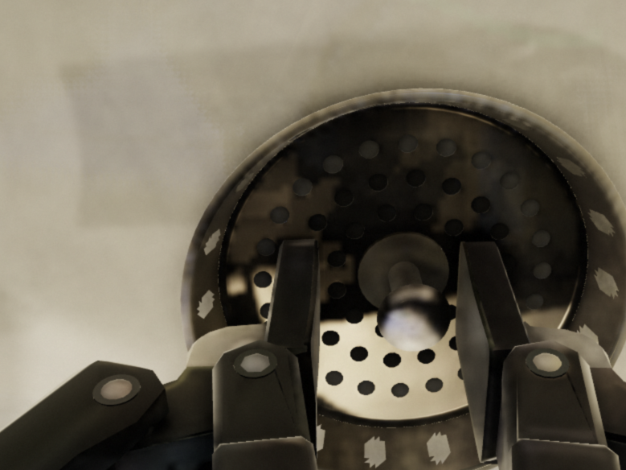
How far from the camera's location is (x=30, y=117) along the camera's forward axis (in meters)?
0.18

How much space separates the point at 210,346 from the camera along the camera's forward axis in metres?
0.14

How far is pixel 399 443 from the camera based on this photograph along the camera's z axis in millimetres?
187

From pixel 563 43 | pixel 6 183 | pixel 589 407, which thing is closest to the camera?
pixel 589 407

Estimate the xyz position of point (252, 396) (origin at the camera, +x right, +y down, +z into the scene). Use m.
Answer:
(-0.008, 0.021, 0.121)

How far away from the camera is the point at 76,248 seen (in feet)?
0.63

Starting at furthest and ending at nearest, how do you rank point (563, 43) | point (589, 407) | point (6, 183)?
point (6, 183) → point (563, 43) → point (589, 407)

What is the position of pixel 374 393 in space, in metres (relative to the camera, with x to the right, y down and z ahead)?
(0.012, 0.032, 0.187)

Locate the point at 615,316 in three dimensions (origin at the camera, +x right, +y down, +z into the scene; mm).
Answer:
(56, 15, 168)

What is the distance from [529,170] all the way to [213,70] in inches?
2.41

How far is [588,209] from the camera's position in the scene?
0.541ft

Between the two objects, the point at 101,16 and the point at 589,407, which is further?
the point at 101,16

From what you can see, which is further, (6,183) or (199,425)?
(6,183)

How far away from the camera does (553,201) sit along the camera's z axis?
0.17m

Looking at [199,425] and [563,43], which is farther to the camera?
[563,43]

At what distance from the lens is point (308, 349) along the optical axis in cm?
13.6

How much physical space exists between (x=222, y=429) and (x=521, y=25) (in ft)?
0.30

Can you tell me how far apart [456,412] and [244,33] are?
8.7cm

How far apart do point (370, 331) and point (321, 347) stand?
0.01 meters

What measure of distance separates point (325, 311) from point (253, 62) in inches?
1.95

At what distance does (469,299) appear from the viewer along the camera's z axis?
153 millimetres

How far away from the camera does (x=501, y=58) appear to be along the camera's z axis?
167 millimetres

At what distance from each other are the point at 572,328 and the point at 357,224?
0.158ft
